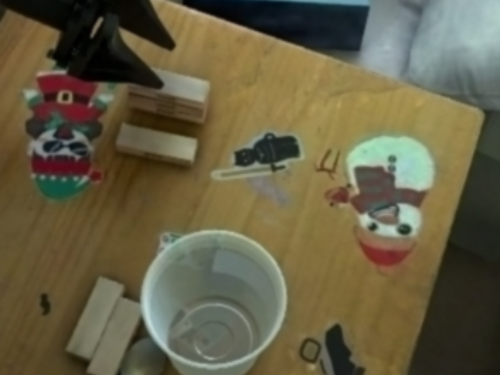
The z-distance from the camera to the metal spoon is 92 centimeters.
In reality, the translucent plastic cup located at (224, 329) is 12 centimeters wide.
